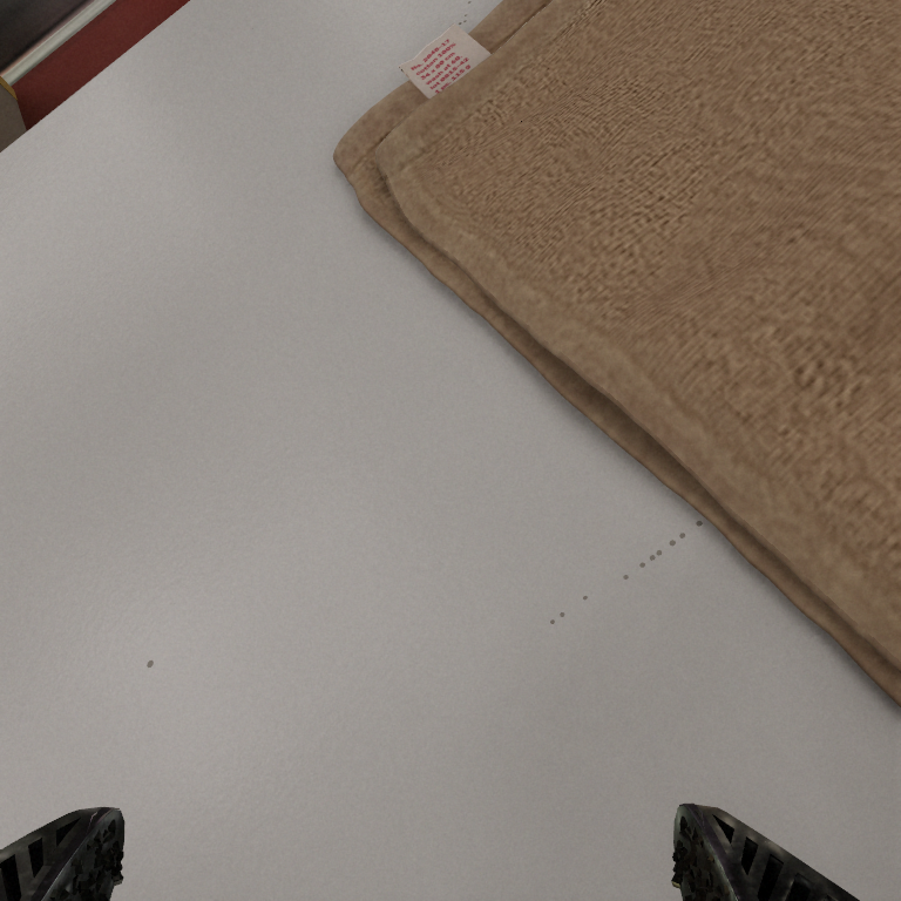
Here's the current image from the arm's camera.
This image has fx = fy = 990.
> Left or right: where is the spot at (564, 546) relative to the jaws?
right
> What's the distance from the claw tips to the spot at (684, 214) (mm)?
195 mm
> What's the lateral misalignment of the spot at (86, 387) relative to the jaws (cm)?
13.4 cm left
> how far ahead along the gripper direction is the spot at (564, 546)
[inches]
4.6 in
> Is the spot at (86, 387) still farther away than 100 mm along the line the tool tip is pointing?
yes
